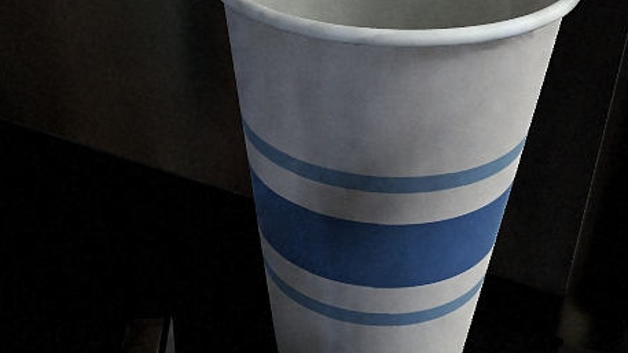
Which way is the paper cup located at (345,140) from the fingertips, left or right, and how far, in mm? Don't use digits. left eight millimetres
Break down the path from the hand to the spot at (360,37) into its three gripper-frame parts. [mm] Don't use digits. left seven millimetres, up fifty millimetres, forward twenty-nine millimetres
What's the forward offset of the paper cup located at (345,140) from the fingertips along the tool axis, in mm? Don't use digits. forty-two millimetres
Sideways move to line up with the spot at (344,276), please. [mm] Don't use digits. left five millimetres
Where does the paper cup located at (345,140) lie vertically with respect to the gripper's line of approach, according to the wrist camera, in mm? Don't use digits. up twenty-six millimetres
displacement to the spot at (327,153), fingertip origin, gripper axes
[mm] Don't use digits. left eleven millimetres, up twenty-three millimetres, forward forty-five millimetres
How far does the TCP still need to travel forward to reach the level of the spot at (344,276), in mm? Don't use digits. fifty-six millimetres
